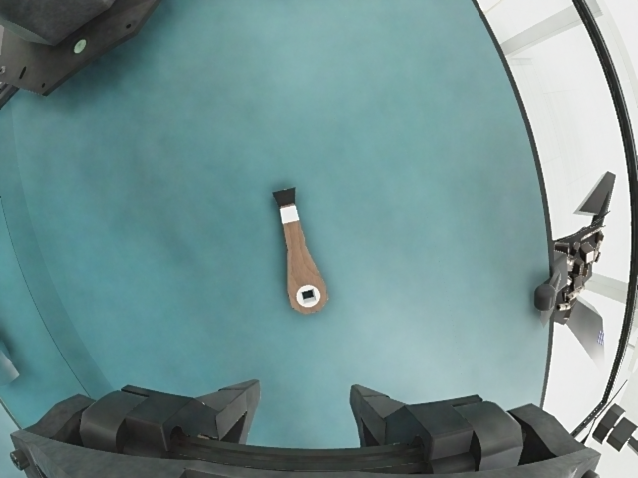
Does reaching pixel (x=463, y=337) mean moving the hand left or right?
Right.
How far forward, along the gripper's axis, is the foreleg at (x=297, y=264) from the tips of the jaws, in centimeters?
3.7 centimeters.
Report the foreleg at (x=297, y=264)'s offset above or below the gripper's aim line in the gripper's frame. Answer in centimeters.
Up: 7.2 centimeters.
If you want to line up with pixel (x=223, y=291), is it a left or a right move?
Left.
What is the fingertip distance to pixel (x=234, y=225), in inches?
4.4 inches.
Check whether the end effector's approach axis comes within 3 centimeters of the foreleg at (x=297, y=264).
No.
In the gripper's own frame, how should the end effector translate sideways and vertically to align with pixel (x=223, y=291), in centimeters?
Left: 5.7 centimeters and up: 5.4 centimeters.
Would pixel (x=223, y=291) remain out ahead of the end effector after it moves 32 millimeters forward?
Yes.
